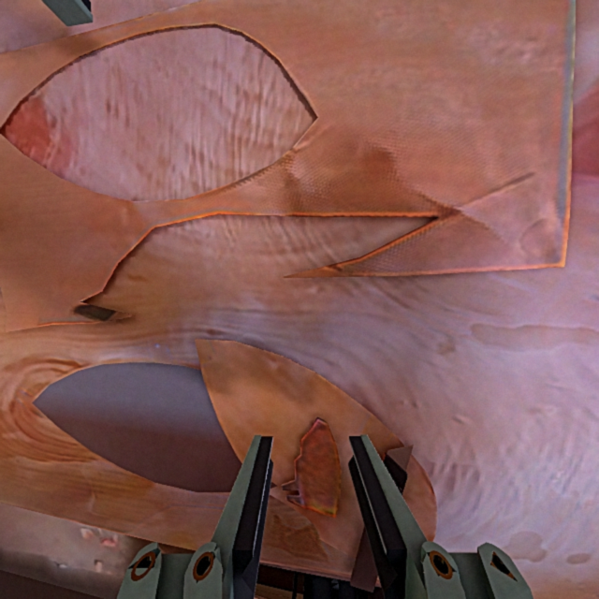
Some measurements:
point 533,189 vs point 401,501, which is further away point 533,189
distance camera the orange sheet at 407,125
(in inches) 5 inches
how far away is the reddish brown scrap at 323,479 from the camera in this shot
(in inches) 6 inches
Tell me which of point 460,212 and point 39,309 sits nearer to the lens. point 460,212
